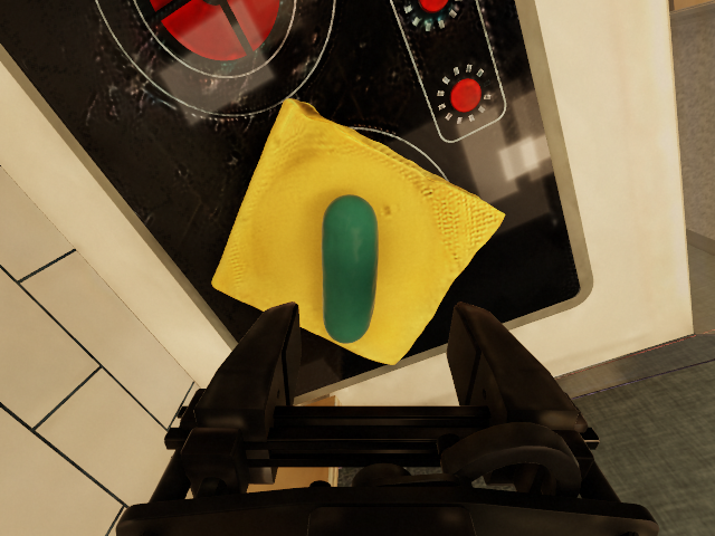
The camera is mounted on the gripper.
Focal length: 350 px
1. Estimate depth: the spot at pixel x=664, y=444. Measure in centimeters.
About 22.9 centimeters.
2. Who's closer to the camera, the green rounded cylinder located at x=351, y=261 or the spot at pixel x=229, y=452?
Going with the spot at pixel x=229, y=452.
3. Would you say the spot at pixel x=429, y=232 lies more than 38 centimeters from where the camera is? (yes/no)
no
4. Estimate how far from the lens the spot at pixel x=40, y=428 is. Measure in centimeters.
13.7 centimeters or so.
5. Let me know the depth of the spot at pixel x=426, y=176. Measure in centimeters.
Roughly 15.1 centimeters.
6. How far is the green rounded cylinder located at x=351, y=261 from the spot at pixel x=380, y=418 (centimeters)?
Somewhere around 6.8 centimeters.
